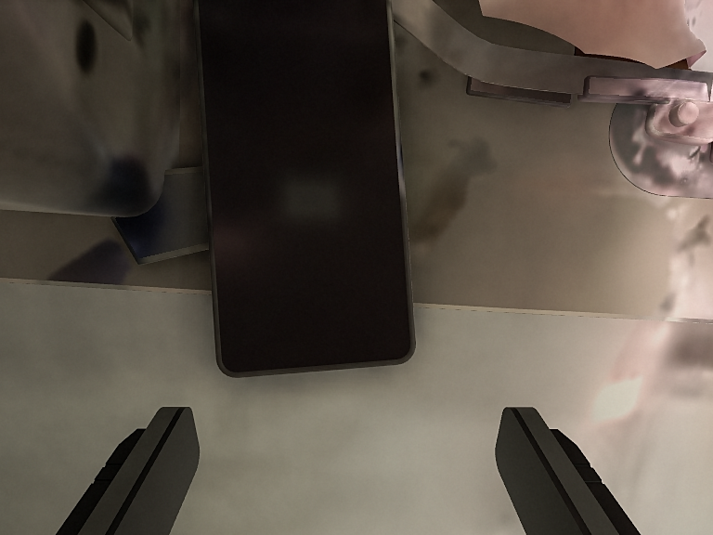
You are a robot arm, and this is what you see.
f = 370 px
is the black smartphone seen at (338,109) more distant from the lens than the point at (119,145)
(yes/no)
yes
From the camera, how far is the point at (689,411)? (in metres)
about 0.168m
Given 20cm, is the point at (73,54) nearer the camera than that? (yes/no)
yes
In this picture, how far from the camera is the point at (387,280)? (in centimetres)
about 14.0cm
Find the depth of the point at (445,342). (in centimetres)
about 16.2cm
